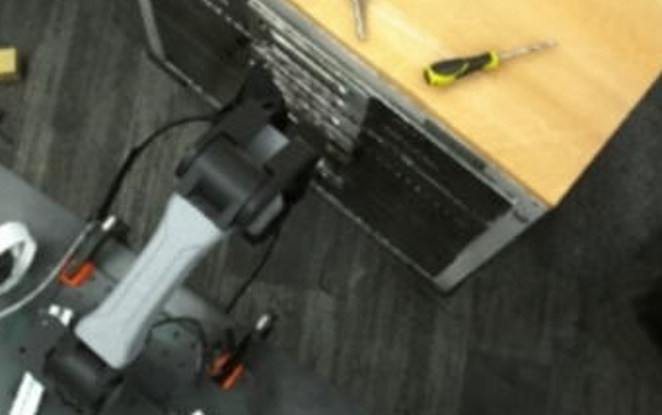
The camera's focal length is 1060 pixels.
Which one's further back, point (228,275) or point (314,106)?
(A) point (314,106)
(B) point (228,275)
B
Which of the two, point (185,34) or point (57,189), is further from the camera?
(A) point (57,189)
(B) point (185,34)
A
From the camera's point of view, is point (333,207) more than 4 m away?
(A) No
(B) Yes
A
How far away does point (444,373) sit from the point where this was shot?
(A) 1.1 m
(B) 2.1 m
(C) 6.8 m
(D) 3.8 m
B
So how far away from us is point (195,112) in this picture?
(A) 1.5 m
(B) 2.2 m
B
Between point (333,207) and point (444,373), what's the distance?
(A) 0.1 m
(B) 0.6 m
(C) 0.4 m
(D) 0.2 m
C
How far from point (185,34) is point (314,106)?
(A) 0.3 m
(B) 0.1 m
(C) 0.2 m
A
